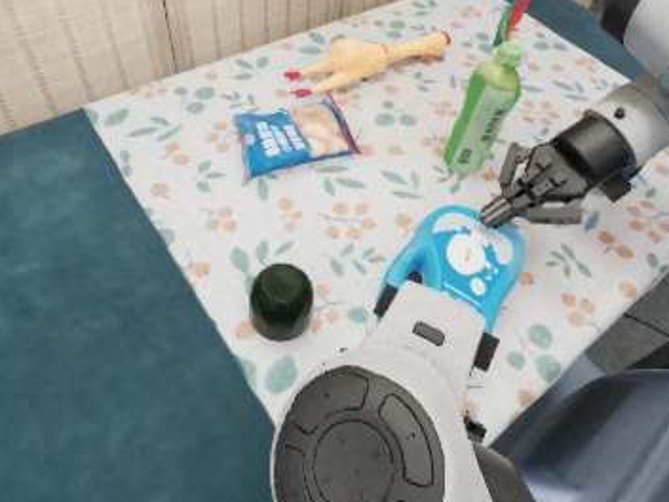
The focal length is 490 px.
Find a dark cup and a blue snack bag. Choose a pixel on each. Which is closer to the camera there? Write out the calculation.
Dark cup: pixel (274, 308), depth ≈ 53.1 cm
Blue snack bag: pixel (295, 139), depth ≈ 74.2 cm
Comparison: 53.1 < 74.2
Answer: dark cup
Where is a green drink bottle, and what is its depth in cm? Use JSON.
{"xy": [479, 120], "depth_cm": 68.8}
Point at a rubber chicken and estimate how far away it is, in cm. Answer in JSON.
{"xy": [352, 54], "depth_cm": 84.9}
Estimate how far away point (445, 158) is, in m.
0.78
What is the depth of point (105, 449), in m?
0.49
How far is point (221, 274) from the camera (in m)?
0.62
